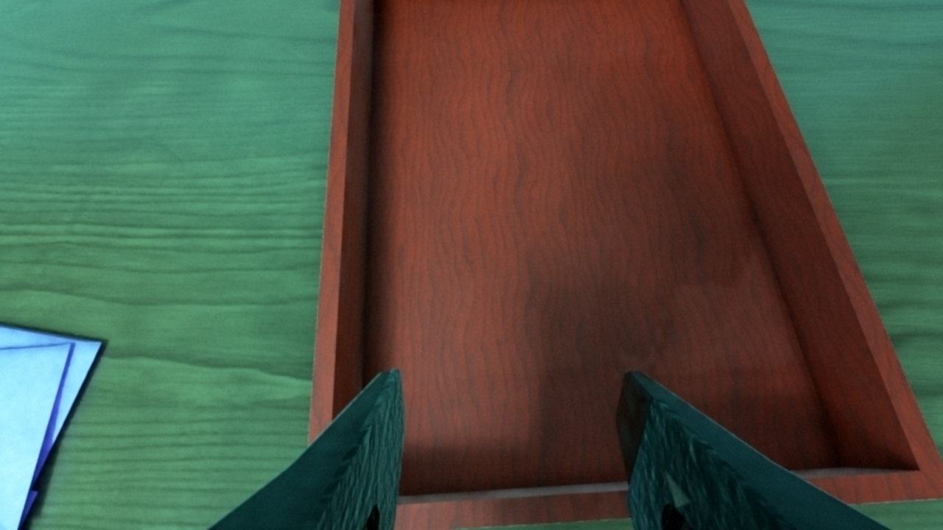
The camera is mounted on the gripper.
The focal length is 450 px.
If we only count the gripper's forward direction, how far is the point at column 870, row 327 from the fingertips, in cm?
6.0 cm
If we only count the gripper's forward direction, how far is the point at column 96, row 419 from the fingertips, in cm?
7.5 cm
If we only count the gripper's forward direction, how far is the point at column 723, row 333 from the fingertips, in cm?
8.8 cm
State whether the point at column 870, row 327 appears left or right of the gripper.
Right
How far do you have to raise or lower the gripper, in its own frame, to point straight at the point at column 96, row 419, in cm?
Down 9.1 cm
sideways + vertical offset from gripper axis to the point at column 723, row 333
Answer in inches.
Right 4.0 in and down 2.1 in
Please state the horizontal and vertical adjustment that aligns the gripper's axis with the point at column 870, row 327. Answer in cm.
Right 13.2 cm and down 2.8 cm
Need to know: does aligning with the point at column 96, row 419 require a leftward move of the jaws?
Yes
